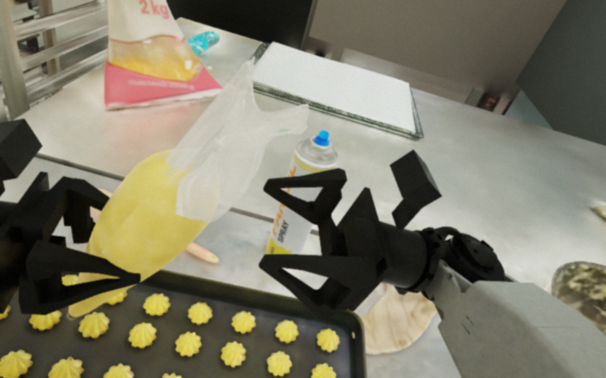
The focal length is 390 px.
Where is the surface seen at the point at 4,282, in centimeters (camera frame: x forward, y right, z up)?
(29.8, -22.8, -7.2)

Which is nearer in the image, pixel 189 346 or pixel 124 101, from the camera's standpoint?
pixel 189 346

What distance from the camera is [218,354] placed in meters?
0.528

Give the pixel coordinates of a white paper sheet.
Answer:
[374,104]

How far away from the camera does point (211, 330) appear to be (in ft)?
1.812

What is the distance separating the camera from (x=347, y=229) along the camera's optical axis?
1.153 feet

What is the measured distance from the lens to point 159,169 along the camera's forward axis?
0.938 ft

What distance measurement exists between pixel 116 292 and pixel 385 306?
446 mm

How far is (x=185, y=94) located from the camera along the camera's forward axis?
1016 millimetres

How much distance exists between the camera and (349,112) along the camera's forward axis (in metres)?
1.189

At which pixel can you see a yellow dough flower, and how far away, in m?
[324, 336], 0.572 m

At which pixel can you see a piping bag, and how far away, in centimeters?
[168,201], 28.2 centimeters

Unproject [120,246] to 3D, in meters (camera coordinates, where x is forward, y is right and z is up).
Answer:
(0.300, -0.141, -0.045)

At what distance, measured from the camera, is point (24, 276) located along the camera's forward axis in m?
0.284

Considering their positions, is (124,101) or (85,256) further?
(124,101)

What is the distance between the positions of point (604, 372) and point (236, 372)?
40.2cm

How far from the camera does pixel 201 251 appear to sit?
2.141ft

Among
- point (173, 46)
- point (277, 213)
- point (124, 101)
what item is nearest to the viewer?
point (277, 213)

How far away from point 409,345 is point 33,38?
155.5 cm

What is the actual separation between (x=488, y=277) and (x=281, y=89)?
0.932 m
